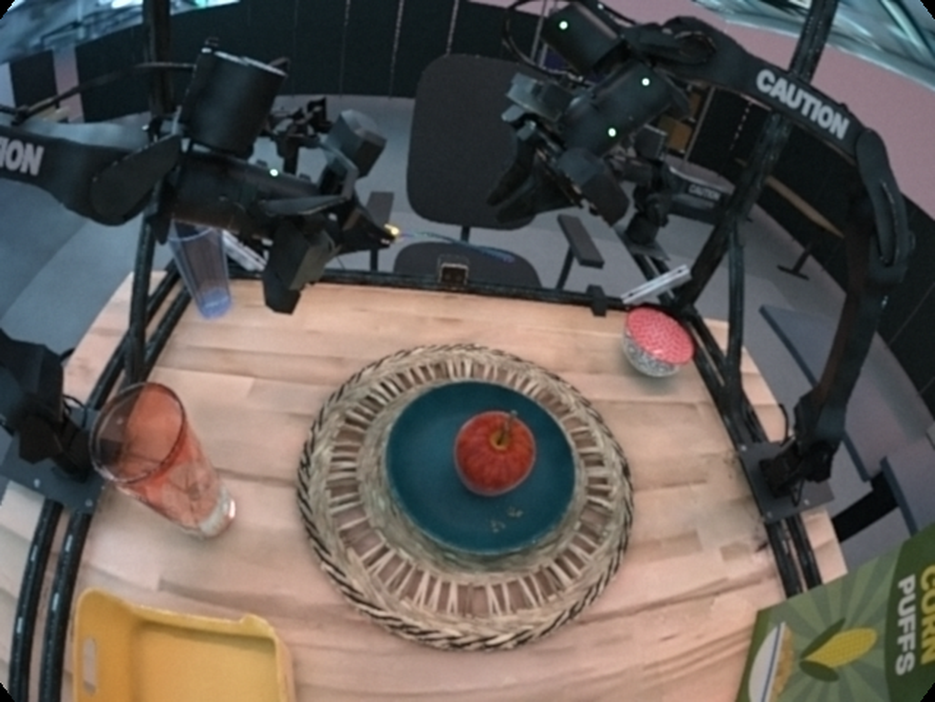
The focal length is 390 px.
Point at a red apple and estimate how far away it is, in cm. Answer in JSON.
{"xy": [488, 467], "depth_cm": 32.7}
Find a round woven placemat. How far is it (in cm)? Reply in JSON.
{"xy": [493, 574], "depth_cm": 33.5}
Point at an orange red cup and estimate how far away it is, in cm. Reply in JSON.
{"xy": [142, 433], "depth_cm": 25.3}
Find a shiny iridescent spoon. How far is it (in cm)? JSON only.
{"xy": [466, 244], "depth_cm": 39.4}
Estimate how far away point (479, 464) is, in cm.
32.9
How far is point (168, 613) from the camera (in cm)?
20.5
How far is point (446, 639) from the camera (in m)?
0.282
